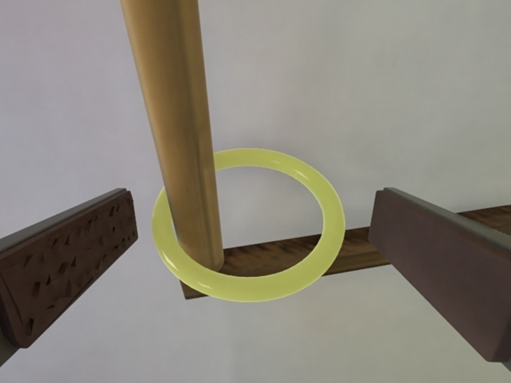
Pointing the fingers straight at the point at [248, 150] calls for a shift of 0 cm to the left and 2 cm up.
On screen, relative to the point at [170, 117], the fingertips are lower.
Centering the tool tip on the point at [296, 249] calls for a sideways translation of 2 cm to the right.
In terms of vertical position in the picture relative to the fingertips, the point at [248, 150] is further up.
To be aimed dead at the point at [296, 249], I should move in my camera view down.
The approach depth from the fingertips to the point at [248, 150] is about 3 cm.
